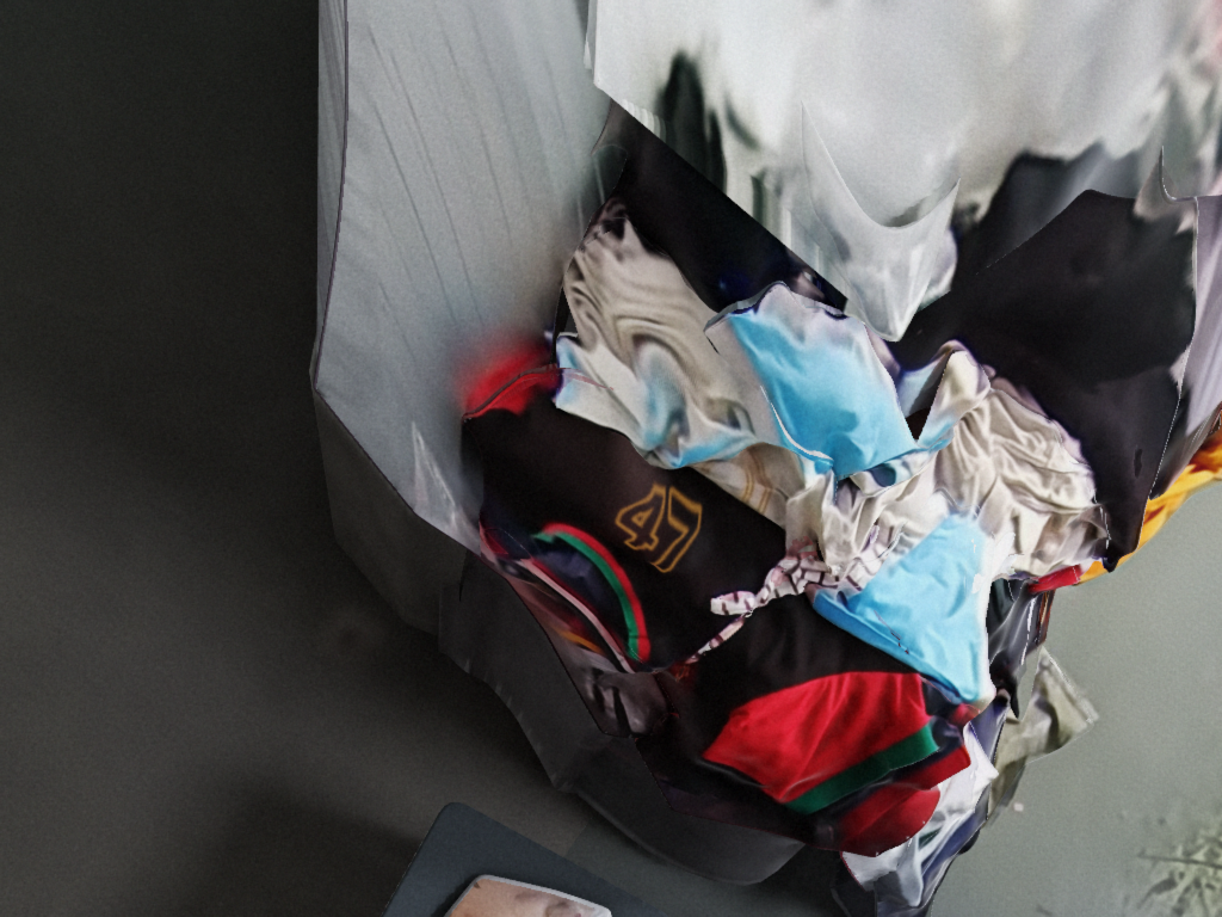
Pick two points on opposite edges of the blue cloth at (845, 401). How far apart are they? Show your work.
Actual span ≈ 21.4 cm
Opposite edges: (753, 296), (897, 460)
Apparent span = √((897 − 753)² + (460 − 296)²) = 218 px
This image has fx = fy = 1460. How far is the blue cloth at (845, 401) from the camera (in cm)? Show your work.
Distance = focal length × actual span ÷ apparent span = 1460 × 21.4 ÷ 218 = 143.3 cm
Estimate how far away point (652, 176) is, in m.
1.502
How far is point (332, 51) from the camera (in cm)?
160.0
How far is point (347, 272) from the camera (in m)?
1.534
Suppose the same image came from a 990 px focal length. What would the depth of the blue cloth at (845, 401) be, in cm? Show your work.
Distance = focal length × actual span ÷ apparent span = 990 × 21.4 ÷ 218 = 97.2 cm
